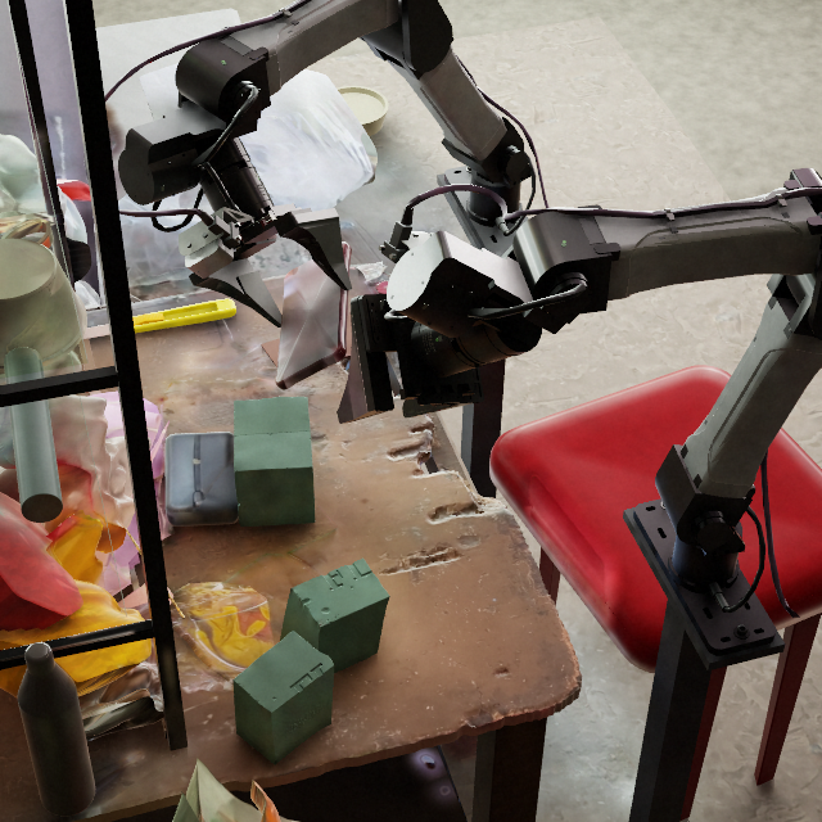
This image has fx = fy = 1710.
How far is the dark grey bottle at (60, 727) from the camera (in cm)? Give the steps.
True span ≈ 4.7 cm
Edge pixels: (25, 734), (83, 723)
Span in pixels = √((83 − 25)² + (734 − 723)²) = 59 px
Depth = focal length × true span / span in pixels = 1710 × 4.7 / 59 = 136.2 cm
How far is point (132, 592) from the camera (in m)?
1.663
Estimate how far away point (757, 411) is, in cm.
152.3
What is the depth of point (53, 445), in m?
1.544
